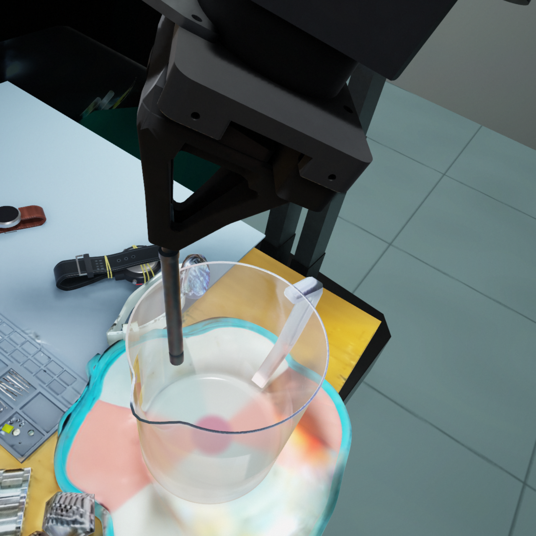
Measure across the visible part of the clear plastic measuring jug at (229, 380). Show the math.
Physical size: about 16.6 cm
Opposite edges: (220, 261), (238, 498)
Size in pixels = sqrt((238 - 220)^2 + (498 - 261)^2) = 238 px
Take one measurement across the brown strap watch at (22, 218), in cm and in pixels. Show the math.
Physical size: about 2.3 cm
Opposite edges: (22, 206), (23, 228)
Size in pixels = sqrt((23 - 22)^2 + (228 - 206)^2) = 22 px
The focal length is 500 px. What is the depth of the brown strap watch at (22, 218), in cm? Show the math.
Depth = focal length * physical size / size in pixels = 500 * 2.3 / 22 = 52.3 cm
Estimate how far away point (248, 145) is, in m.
0.171
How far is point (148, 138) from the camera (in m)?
0.168
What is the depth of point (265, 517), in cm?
37.0
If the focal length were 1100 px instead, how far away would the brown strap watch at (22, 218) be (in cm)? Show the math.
Depth = focal length * physical size / size in pixels = 1100 * 2.3 / 22 = 115.0 cm
